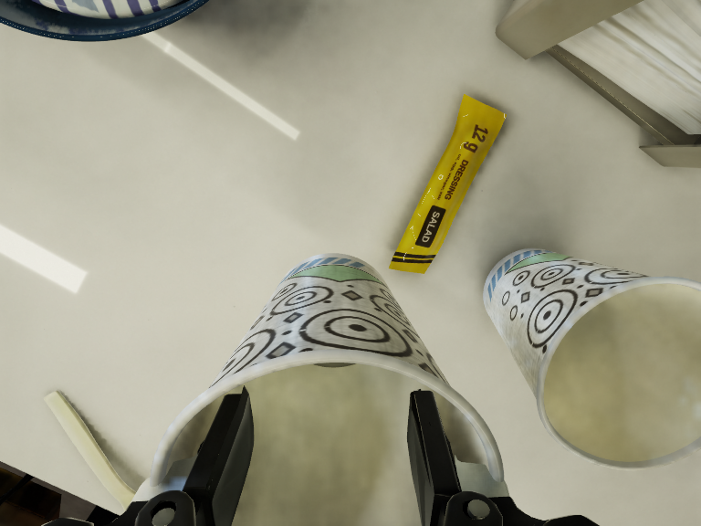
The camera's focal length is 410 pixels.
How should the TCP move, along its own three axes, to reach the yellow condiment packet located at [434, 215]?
Right by 58 millimeters / up by 29 millimeters / forward by 136 millimeters
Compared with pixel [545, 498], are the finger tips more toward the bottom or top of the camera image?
Top
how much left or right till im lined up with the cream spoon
Left by 170 millimeters
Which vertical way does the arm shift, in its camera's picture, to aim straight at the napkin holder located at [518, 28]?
Up
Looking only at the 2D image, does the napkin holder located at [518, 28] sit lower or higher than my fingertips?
Higher
